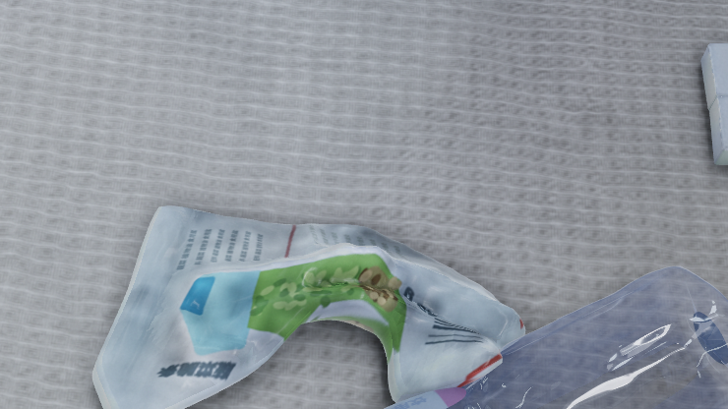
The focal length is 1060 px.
Operator: Distance of pixel (112, 315) from the lens, in centimeters?
Robot: 48.4 cm
Operator: Pixel (641, 144) is how far from the camera, in centimeters?
Robot: 51.6 cm
Operator: How far apart, point to point, are pixel (641, 144) and pixel (598, 263), in centimeters?
Robot: 6.8 cm
Operator: Pixel (677, 242) closer than 39 cm to the lens? Yes or no?
Robot: no
